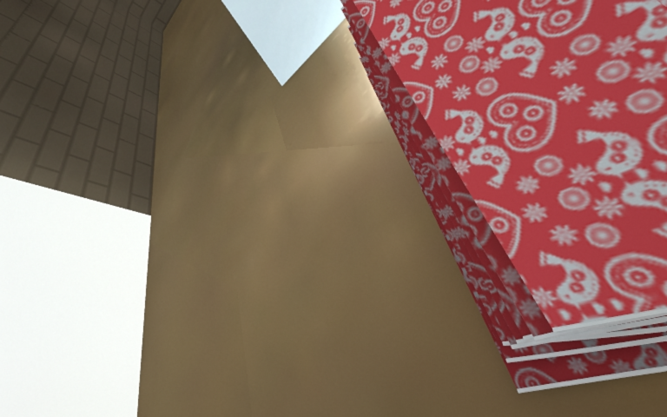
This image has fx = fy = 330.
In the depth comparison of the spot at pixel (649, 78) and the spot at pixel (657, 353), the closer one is the spot at pixel (649, 78).
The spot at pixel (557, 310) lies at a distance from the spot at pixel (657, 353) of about 17.3 centimeters.
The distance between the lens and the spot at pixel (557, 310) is 26.3 centimeters.
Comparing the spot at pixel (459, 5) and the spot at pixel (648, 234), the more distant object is the spot at pixel (459, 5).
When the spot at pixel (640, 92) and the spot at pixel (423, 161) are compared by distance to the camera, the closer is the spot at pixel (640, 92).
